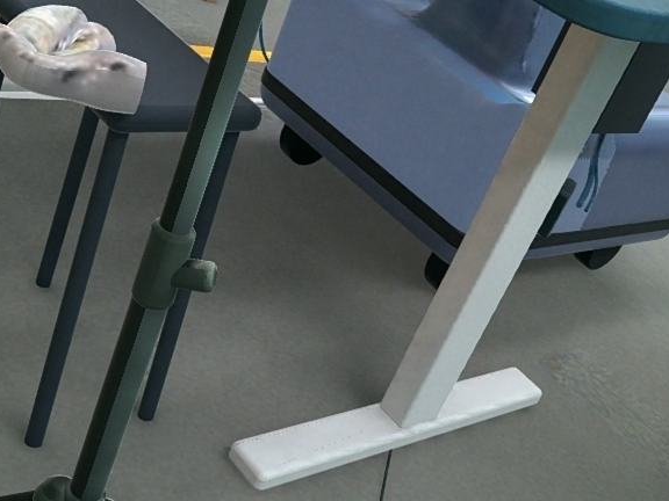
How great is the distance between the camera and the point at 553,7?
0.895 meters

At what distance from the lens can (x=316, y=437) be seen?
55.65 inches

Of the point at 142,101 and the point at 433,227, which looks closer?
the point at 142,101

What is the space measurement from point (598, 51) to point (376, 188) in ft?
2.326

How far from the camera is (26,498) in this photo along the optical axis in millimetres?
703

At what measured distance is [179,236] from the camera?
58.7cm

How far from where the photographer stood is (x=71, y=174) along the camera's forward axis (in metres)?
1.419

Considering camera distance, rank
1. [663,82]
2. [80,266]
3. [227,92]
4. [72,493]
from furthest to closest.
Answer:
[663,82], [80,266], [72,493], [227,92]

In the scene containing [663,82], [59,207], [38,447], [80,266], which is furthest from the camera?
[663,82]

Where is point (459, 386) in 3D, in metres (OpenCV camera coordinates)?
(0.191, 0.209, 1.647)

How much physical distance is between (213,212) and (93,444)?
0.586 meters

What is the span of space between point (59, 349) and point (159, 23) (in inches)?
15.79

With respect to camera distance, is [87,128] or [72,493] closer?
[72,493]

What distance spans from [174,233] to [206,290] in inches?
1.47

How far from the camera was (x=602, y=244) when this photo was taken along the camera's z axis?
6.778ft

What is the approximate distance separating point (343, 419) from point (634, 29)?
0.741 metres

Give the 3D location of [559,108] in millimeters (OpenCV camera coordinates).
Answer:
(265, -168, 1270)

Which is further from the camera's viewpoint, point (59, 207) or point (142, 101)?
point (59, 207)

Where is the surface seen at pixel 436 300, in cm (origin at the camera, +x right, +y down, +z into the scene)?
(13.5, 6.7, 143.0)

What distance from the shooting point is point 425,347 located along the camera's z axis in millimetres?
1450

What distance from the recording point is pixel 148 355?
63.0 cm

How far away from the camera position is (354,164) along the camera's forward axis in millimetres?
1924

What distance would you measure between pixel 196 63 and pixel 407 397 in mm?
559
